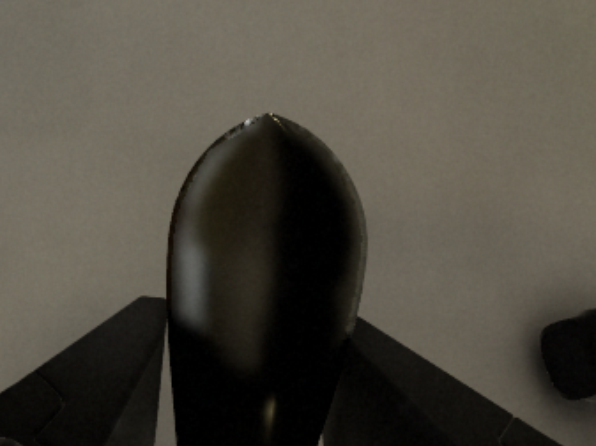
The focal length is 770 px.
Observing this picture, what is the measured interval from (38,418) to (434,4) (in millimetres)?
271

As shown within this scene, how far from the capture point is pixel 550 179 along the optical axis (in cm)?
29.8

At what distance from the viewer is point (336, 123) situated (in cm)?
26.1

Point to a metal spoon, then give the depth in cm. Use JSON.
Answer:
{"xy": [283, 252], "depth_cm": 9.9}

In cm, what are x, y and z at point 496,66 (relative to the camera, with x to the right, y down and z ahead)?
(7.0, -5.6, 30.9)

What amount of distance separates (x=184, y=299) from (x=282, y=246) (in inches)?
0.57

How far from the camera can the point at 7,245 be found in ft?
0.621

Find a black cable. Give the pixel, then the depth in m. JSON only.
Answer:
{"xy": [584, 360], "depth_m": 0.245}

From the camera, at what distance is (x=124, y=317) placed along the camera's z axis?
95mm

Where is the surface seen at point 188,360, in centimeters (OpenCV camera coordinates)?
(-1.4, 1.8, 9.9)

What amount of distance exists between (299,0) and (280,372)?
0.658 ft

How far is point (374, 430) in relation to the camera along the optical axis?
89 mm

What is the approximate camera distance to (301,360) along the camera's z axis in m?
0.097

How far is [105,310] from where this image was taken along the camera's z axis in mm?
195

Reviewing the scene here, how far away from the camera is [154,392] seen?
0.092 metres

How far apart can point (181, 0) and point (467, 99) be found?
0.109 m
